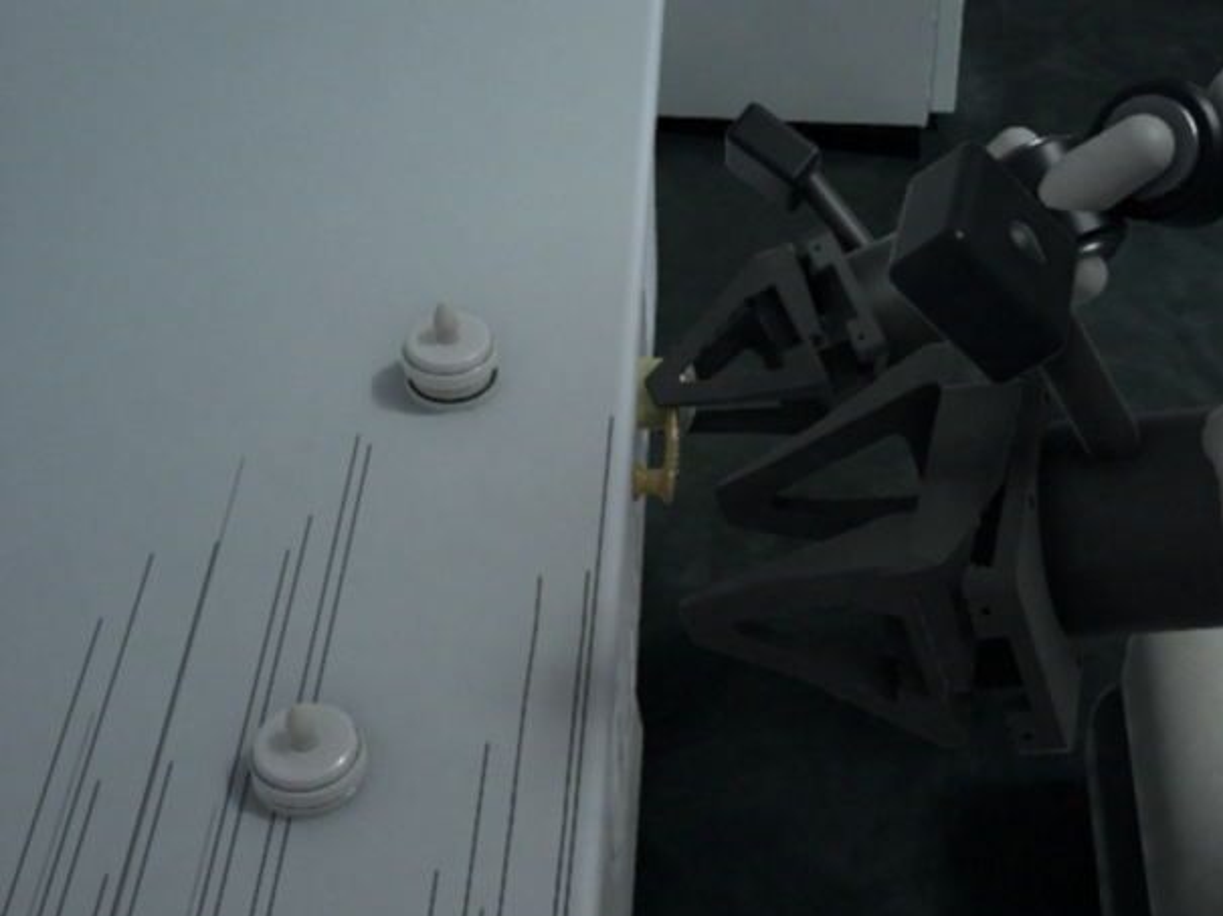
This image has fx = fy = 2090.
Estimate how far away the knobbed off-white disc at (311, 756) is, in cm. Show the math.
Real size ≈ 3.0 cm
Opposite edges: (249, 756), (365, 756)
Size in pixels = 365 − 249 = 116 px
Distance from the camera = focal length × real size ÷ size in pixels = 2090 × 3.0 ÷ 116 = 54.1 cm
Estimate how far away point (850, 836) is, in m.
1.105
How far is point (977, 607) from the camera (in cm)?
49.8
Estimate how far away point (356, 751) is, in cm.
54.2
